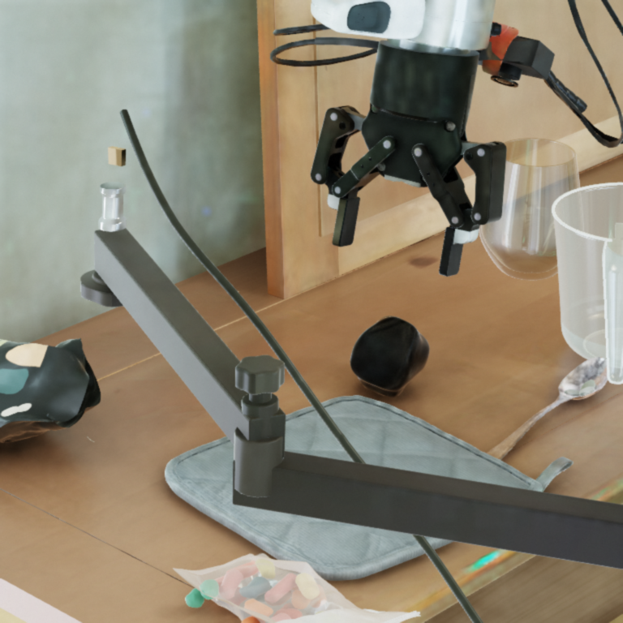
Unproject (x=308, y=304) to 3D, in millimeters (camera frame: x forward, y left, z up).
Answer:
(2011, 2, 6)

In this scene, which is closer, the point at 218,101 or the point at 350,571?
the point at 350,571

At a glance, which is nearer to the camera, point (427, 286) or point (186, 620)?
point (186, 620)

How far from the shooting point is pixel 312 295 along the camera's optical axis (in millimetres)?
2028

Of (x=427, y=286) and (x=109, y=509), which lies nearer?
(x=109, y=509)

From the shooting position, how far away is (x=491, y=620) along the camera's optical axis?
1990 mm

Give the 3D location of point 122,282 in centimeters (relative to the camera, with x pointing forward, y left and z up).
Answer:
(127.7, 10.2, 1.6)

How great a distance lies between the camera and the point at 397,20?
1706mm

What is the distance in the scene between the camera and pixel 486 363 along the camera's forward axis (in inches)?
75.39

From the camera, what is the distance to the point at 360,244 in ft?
6.807

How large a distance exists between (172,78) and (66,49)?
5.06 inches

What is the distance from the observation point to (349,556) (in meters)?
1.614

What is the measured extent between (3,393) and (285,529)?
24.0 centimetres

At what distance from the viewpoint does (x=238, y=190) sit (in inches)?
82.06

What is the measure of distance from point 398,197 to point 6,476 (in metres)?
0.521

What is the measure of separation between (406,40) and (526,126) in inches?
19.57

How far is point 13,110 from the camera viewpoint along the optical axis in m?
1.853

